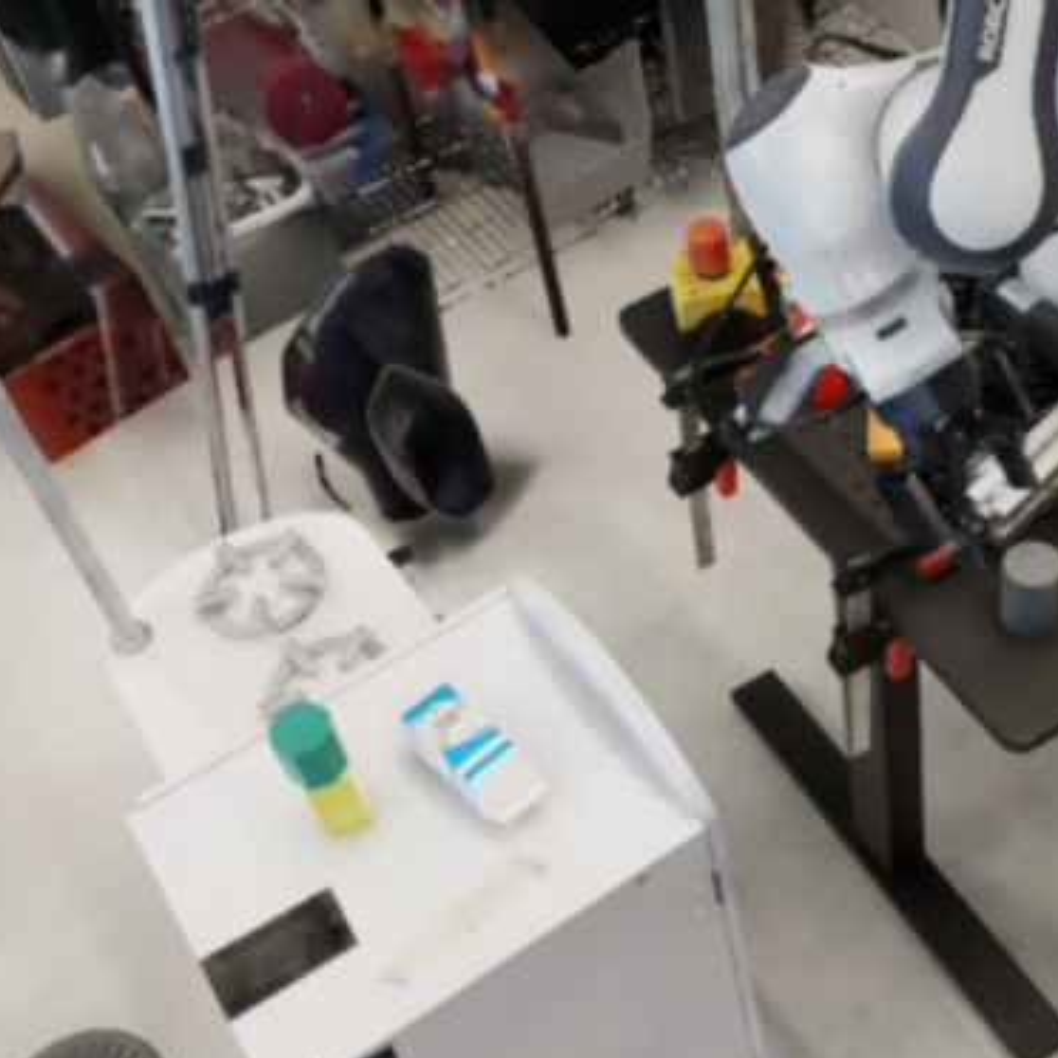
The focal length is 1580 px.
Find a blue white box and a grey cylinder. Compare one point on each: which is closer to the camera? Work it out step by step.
Blue white box: pixel (462, 760), depth ≈ 99.4 cm
Grey cylinder: pixel (1045, 570), depth ≈ 115.4 cm
Comparison: 99.4 < 115.4
Closer to the camera: blue white box
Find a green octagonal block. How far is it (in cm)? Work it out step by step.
Location: (302, 752)
Edges: (288, 705), (327, 784)
Size in pixels = sqrt((327 - 288)^2 + (784 - 705)^2) = 88 px
Physical size ≈ 5.4 cm
Depth = focal length * physical size / size in pixels = 1580 * 5.4 / 88 = 97.0 cm
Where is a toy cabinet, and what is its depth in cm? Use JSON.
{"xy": [575, 647], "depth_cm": 104.5}
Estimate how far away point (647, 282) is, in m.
2.615
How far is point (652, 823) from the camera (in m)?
0.997
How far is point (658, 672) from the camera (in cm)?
209.9
